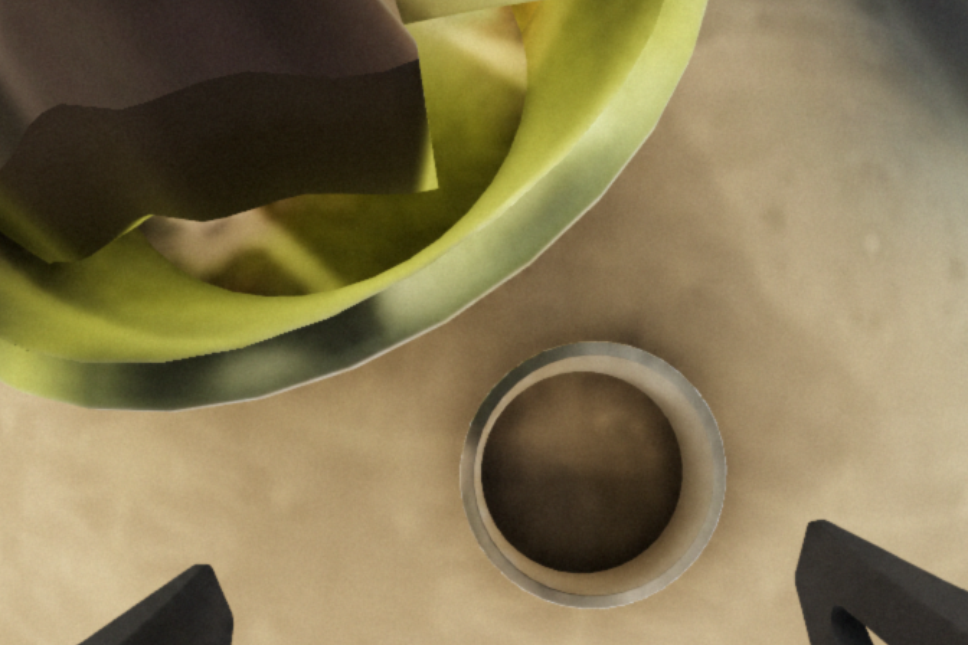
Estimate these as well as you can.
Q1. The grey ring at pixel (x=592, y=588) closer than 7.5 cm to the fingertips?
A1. Yep.

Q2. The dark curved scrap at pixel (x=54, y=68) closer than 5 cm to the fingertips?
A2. Nope.

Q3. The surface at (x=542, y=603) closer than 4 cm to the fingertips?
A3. Nope.

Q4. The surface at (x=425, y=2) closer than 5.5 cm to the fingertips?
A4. Nope.

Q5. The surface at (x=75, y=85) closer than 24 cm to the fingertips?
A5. Yep.

